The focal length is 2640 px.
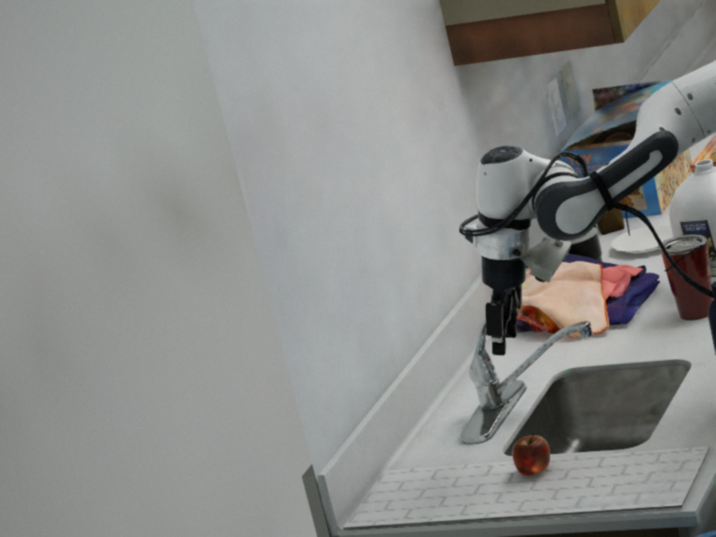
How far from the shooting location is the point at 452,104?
16.667 feet

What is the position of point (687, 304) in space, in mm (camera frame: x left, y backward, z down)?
(-613, -4908, 67)

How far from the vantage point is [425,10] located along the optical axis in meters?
5.00

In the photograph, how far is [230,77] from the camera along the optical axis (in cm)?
419.9

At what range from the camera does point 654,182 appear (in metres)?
5.53

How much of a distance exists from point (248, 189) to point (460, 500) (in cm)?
63.4

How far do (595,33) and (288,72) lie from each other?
0.82 metres

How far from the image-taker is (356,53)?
467.4cm

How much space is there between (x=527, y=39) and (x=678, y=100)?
2.446 ft

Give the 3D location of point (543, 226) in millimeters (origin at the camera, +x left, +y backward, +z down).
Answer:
(-302, -4302, -69)

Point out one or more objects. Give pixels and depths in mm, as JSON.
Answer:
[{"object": "faucet spout", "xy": [492, 397], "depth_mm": 4683}, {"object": "red apple", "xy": [529, 447], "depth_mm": 4379}, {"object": "chrome faucet", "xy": [482, 363], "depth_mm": 4669}, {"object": "pink cloth", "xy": [612, 276], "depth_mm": 5128}, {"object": "white brick pattern mat", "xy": [613, 493], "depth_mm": 4256}]

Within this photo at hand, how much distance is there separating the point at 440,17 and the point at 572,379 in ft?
2.48

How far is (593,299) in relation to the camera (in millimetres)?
5008

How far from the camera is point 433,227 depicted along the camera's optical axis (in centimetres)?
493.4

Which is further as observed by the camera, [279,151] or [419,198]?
[419,198]

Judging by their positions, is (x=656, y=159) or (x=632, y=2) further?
(x=632, y=2)

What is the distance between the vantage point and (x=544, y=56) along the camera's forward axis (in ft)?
18.38
